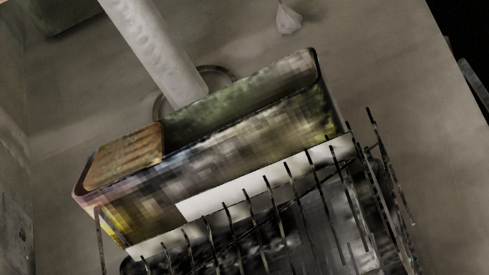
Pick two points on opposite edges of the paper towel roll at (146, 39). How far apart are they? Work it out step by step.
True size ≈ 6.0 cm
Endpoints: (132, 50), (168, 25)
Size in the image = √((168 − 132)² + (50 − 25)²) = 44 px
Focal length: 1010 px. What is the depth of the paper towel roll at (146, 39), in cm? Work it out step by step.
Depth = focal length × true size / size in the image = 1010 × 6.0 / 44 = 137.7 cm
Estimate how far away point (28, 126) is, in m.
1.632
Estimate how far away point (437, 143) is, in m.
1.266
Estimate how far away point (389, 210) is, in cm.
115.9
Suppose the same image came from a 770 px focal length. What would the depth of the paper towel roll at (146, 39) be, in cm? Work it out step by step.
Depth = focal length × true size / size in the image = 770 × 6.0 / 44 = 105.0 cm
